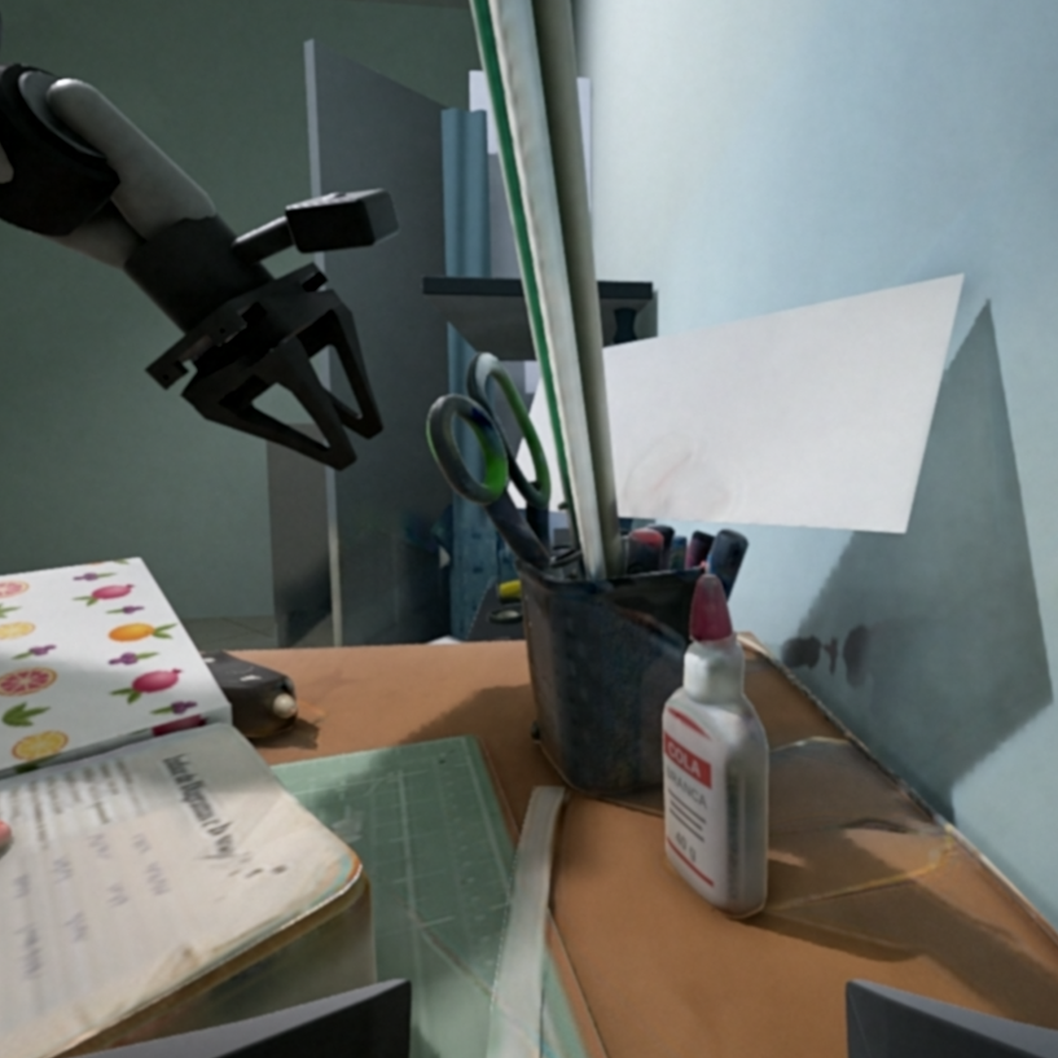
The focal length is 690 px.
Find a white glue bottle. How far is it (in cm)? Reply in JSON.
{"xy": [733, 794], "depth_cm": 22.3}
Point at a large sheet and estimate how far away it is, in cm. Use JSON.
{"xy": [725, 404], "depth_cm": 33.0}
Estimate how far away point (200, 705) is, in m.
0.255
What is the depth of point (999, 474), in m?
0.251
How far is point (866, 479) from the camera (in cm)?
25.4
